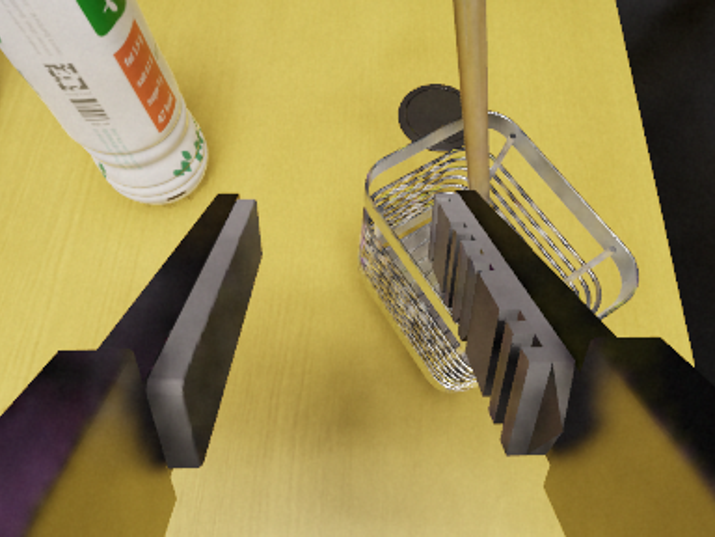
Q1. Along the viewing direction, how far away is the white drink bottle at (149, 157) in centimeters?
A1. 24.4 cm

Q2. Along the viewing direction, how far away is the wooden-handled spoon at (472, 97) in centimeters?
A2. 18.5 cm

Q3. Along the viewing direction, how far away is point (300, 245) in centimeters?
A3. 28.7 cm

Q4. Along the viewing direction, how far away is the silver wire basket at (419, 291) in centimeters?
A4. 27.0 cm

Q5. Along the viewing direction, how far away is point (120, 68) in centimeters?
A5. 19.3 cm

